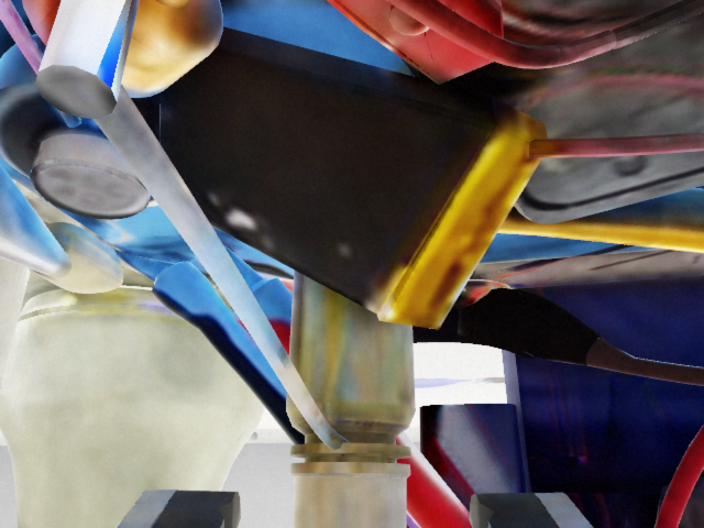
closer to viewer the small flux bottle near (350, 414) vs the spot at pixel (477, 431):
the small flux bottle near (350, 414)
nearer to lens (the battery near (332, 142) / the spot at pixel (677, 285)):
the battery near (332, 142)
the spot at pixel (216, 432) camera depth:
151 mm
